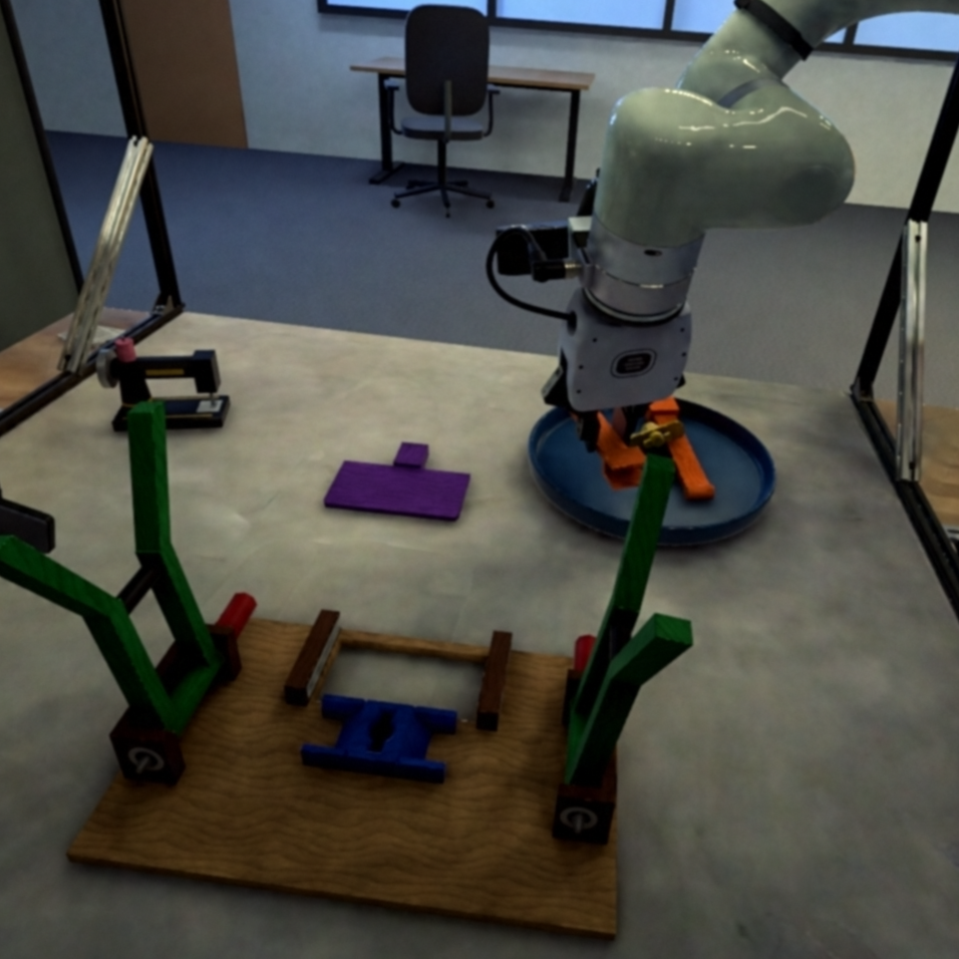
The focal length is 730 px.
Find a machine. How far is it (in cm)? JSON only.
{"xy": [206, 410], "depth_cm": 79.1}
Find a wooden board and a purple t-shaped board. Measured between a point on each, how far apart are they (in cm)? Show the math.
Wooden board: pixel (452, 832), depth ≈ 42.3 cm
Purple t-shaped board: pixel (365, 489), depth ≈ 69.9 cm
Gap across the image ≈ 20.7 cm
Depth gap = 69.9 - 42.3 = 27.6 cm
Distance = √(gap across the image² + depth gap²) = √(20.7² + 27.6²) = 34.5 cm
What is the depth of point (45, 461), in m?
0.718
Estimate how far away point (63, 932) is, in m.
0.375
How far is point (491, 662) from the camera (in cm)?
50.7
